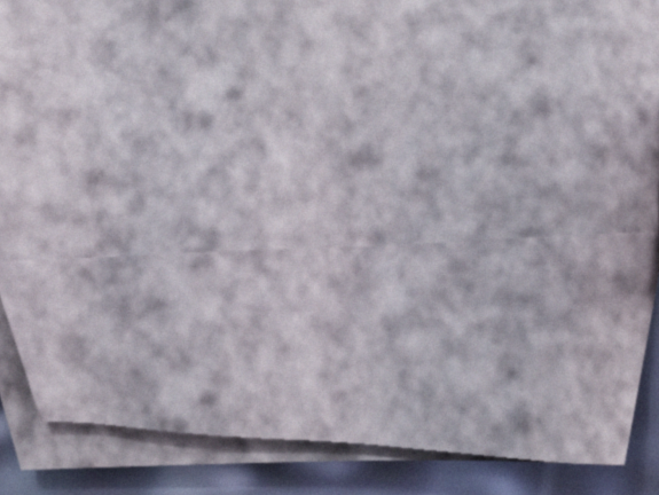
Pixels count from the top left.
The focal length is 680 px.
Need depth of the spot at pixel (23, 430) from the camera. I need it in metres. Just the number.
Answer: 0.073
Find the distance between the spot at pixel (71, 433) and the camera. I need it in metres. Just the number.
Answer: 0.073
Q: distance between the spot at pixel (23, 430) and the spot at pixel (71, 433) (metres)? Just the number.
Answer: 0.005
